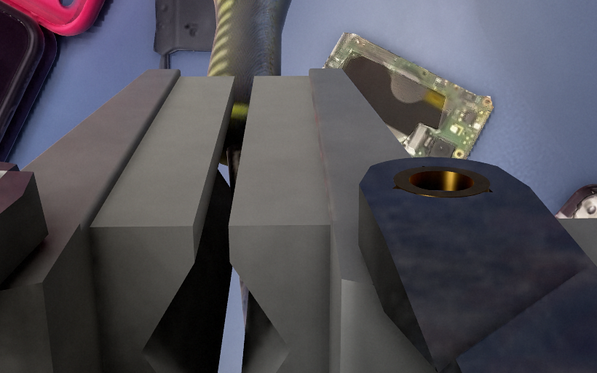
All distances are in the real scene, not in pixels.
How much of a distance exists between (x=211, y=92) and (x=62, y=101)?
256 mm

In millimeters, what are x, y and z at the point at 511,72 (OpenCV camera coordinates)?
(79, -42, 302)

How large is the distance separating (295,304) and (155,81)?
5.1 centimetres

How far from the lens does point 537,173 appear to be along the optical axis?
0.30 metres

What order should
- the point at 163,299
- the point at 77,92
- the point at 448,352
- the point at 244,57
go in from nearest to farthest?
the point at 448,352, the point at 163,299, the point at 244,57, the point at 77,92

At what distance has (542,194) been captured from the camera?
0.30 m

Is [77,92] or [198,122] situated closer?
[198,122]

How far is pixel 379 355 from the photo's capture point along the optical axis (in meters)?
0.05

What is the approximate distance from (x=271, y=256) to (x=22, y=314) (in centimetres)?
1.9

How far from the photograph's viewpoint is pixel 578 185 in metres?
0.30

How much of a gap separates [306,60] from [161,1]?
0.06m

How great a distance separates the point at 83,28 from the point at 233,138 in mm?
231

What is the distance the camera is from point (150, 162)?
74 millimetres

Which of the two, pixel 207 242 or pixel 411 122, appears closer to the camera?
pixel 207 242

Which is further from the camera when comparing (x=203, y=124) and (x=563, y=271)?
(x=203, y=124)

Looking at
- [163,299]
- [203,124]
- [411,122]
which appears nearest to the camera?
[163,299]

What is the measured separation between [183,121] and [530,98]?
0.770ft

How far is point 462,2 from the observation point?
30.6 cm

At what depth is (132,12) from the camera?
33.5 cm

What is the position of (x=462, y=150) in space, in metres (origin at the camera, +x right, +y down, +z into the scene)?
(0.061, -0.013, 0.302)

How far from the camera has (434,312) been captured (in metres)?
0.04

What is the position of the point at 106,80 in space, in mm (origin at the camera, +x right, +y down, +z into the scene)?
(-79, -44, 338)

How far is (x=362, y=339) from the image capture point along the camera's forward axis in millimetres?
49
